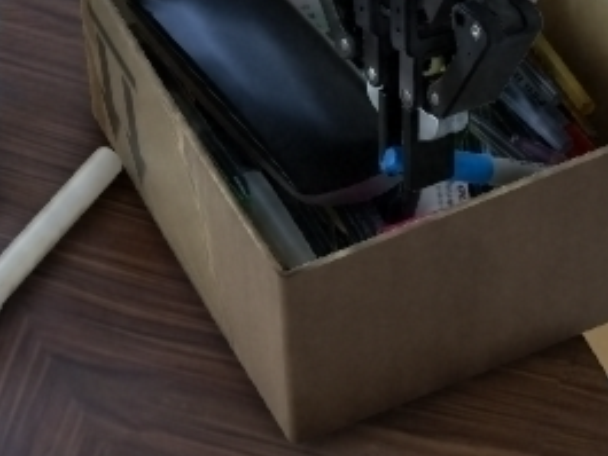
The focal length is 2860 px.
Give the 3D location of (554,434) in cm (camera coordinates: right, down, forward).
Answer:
(10.6, 8.7, 121.0)

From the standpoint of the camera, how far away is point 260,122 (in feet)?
4.028

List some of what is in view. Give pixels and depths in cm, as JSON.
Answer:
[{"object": "black glasses case", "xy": [336, 136], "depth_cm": 122.0}]

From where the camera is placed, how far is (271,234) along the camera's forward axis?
1.208m

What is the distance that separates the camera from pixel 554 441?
1.207m

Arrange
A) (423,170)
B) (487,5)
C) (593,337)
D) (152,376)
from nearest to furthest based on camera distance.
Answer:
(487,5)
(423,170)
(152,376)
(593,337)

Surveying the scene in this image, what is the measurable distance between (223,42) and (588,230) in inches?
7.25

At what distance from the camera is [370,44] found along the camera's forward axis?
1.142 meters

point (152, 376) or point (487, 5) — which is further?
point (152, 376)

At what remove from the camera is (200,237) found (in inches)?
48.35

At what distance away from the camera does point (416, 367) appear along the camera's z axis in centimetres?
120.9

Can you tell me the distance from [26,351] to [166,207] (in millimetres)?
89

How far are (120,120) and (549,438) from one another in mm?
251

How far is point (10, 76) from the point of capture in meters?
1.378

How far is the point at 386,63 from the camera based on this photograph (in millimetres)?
1143

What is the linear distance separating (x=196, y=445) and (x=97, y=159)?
16.9cm

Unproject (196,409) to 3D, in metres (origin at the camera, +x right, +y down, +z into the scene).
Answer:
(-0.046, 0.077, 1.226)

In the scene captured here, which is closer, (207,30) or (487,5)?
(487,5)
